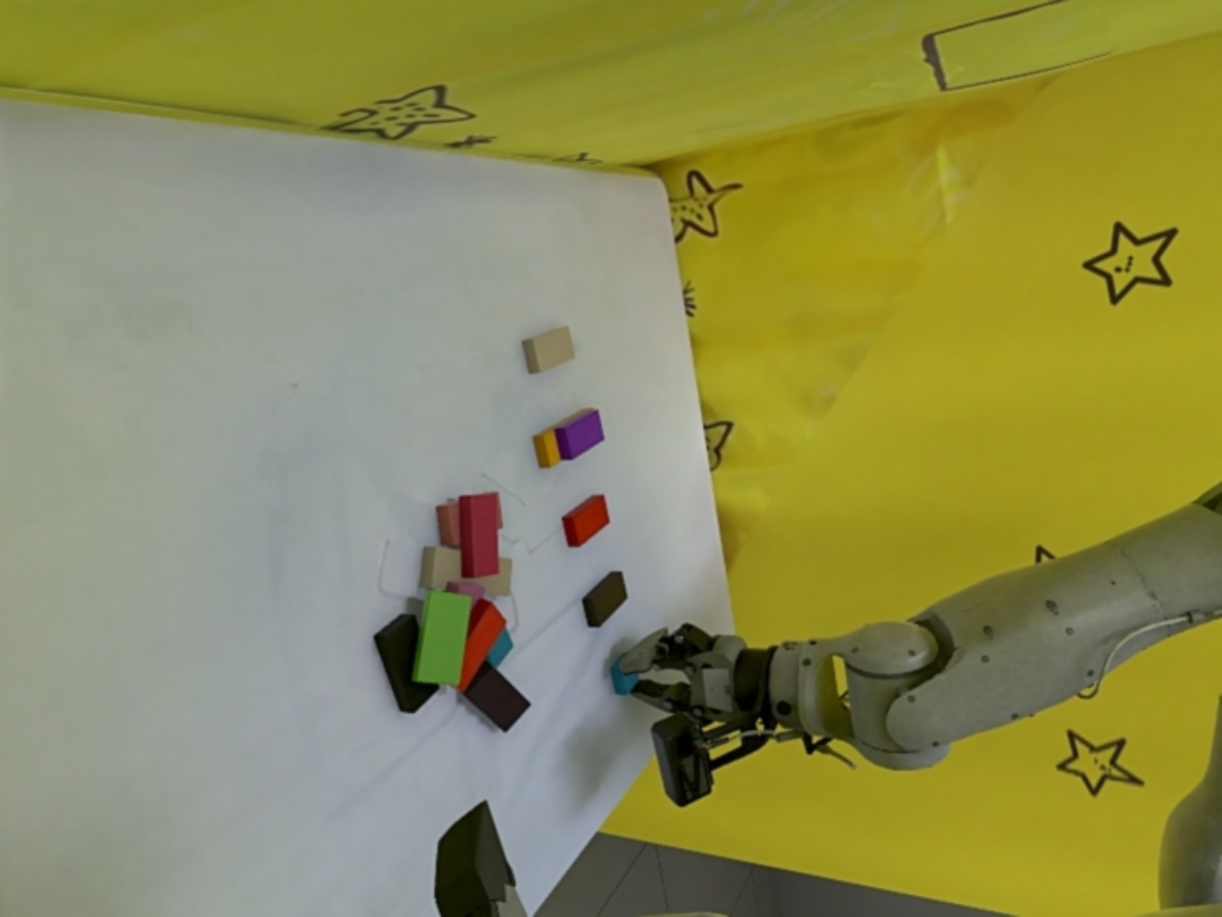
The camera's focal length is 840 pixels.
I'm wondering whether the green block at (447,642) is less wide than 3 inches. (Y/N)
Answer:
Y.
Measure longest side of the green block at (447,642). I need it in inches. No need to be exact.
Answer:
2
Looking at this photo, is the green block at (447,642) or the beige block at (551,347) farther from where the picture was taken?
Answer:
beige block
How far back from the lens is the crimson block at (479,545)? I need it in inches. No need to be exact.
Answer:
24
